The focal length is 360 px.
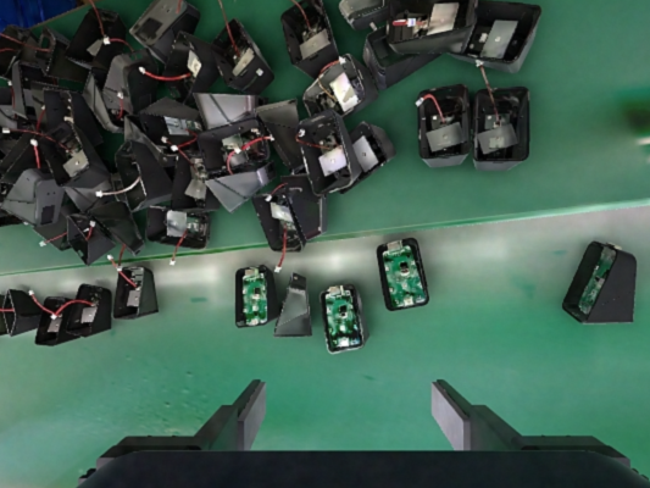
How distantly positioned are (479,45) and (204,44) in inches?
10.14

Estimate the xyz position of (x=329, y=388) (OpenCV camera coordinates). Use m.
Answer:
(0.006, 0.168, 0.416)

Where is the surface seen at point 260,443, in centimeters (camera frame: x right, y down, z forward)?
(-8.2, 25.6, 46.0)

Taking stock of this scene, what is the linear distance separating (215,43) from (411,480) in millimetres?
405

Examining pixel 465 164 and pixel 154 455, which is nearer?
pixel 154 455

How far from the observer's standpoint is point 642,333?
310mm

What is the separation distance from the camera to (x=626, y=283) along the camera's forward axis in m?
0.278

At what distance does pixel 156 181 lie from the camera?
0.372 m

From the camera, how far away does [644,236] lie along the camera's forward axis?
11.78 inches

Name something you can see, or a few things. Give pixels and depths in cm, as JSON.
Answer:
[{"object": "housing", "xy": [303, 26], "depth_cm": 35.1}]

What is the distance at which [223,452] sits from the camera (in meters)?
0.098

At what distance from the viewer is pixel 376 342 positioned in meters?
0.389

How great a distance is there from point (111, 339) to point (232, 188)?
1.045 ft

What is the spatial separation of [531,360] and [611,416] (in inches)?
3.35

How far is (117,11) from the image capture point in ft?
1.361

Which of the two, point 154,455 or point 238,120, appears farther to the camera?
point 238,120

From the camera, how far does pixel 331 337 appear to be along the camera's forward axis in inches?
14.62

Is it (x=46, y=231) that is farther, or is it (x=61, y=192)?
(x=46, y=231)
